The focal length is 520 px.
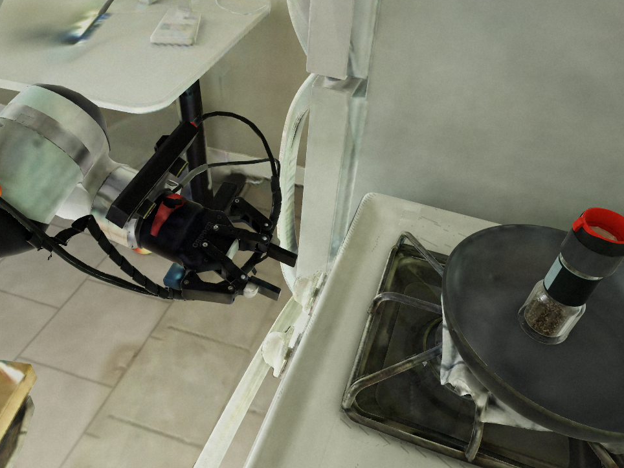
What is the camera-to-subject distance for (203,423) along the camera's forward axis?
136.2 cm

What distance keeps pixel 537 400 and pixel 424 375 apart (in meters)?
0.108

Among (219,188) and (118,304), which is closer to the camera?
(118,304)

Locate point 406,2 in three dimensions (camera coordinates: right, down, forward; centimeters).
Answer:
(9.4, -23.0, 51.0)

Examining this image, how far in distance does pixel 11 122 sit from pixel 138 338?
1.162m

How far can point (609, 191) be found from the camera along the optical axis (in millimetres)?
565

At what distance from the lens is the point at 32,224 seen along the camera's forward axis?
1.567 ft

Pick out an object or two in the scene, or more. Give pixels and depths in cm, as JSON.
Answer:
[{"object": "pepper grinder", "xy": [540, 313], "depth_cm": 41.7}, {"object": "desk lamp", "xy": [183, 22], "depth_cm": 140.4}, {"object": "grate", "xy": [360, 383], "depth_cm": 40.2}, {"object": "burner knob", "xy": [305, 283], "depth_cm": 58.6}, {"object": "white oven door handle", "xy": [212, 456], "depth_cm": 51.7}]

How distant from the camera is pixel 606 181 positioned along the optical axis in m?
0.559

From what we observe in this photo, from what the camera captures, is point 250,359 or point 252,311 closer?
point 250,359

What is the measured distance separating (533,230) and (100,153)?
45.0cm

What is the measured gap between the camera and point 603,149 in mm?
538

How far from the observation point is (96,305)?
1625mm

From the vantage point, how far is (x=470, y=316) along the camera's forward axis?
0.442 metres

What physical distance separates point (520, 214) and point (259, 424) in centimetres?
99.5

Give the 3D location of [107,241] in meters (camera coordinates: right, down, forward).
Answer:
(-0.199, 0.008, 0.506)

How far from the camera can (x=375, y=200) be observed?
2.024 feet

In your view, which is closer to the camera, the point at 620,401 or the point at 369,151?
the point at 620,401
